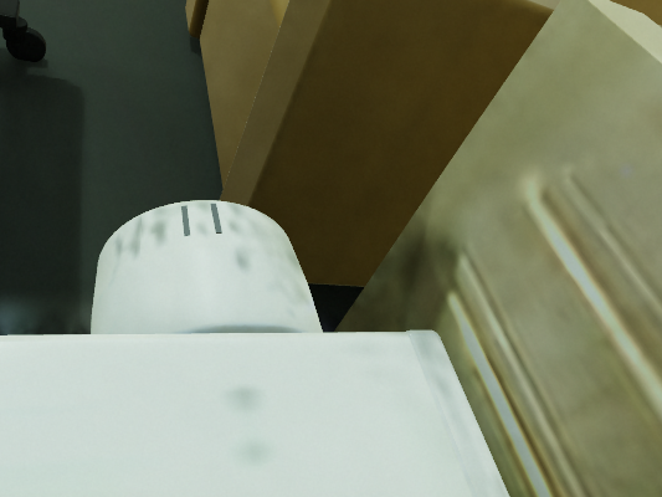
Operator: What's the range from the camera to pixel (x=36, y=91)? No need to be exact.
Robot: 104 cm.
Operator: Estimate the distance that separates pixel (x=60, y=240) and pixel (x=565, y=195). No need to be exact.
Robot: 73 cm.
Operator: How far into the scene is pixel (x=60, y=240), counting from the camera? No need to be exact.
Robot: 84 cm.
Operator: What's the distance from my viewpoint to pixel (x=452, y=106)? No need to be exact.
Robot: 70 cm.
